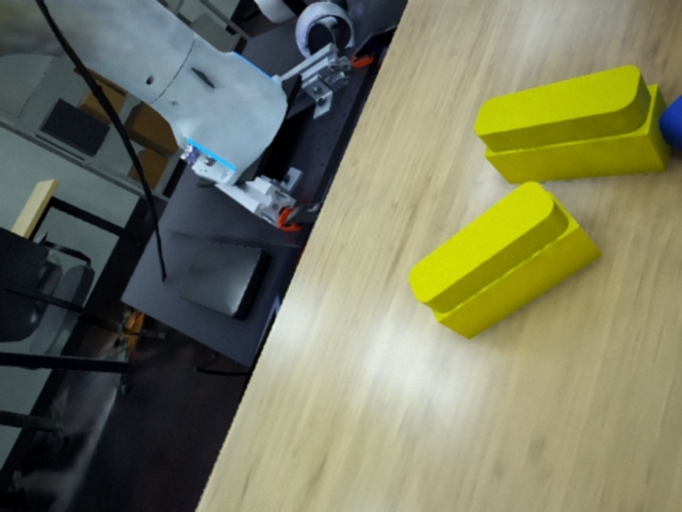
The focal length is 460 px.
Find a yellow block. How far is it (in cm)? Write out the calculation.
Location: (459, 282)
Edges: (434, 316), (570, 213)
Size in pixels = sqrt((570 - 434)**2 + (316 - 213)**2) = 171 px
Physical size ~ 9.5 cm
Distance = focal length * physical size / size in pixels = 460 * 9.5 / 171 = 25.6 cm
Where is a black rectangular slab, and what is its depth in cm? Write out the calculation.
Location: (228, 275)
Edges: (211, 310), (237, 246)
Size in pixels = sqrt((237 - 211)**2 + (310 - 246)**2) = 69 px
Physical size ~ 9.6 cm
Distance = focal length * physical size / size in pixels = 460 * 9.6 / 69 = 64.0 cm
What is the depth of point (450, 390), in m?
0.295
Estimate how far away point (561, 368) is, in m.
0.254
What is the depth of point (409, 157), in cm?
42.0
